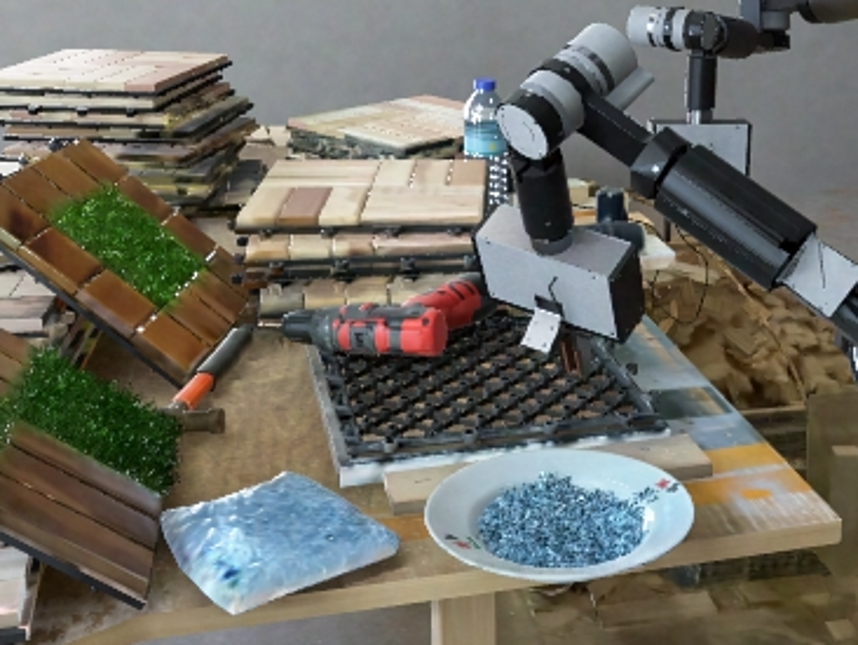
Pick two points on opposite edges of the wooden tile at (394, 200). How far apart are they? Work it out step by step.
Actual size: about 29.0 cm
Endpoints: (248, 200), (487, 200)
Size in pixels = 487 - 248 = 239 px
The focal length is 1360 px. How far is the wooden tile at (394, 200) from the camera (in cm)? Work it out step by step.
Distance = focal length * actual size / size in pixels = 1360 * 29.0 / 239 = 165.0 cm
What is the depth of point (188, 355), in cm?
142.4
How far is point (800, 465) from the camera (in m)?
2.484
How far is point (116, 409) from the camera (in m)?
1.214
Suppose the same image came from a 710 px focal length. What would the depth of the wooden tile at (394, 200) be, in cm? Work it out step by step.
Distance = focal length * actual size / size in pixels = 710 * 29.0 / 239 = 86.2 cm
